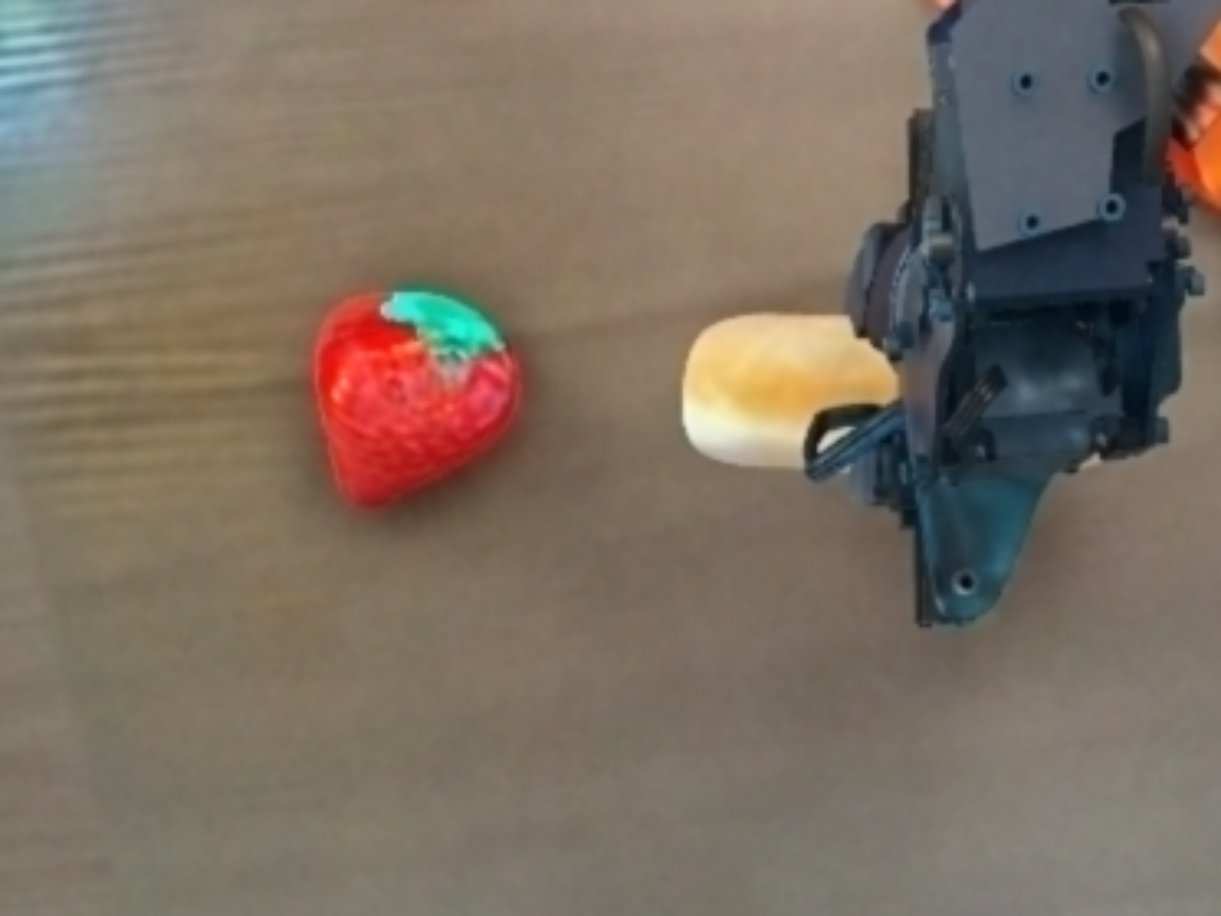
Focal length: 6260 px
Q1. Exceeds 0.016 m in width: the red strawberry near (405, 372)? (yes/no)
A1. yes

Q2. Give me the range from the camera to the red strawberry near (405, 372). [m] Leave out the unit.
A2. 1.25

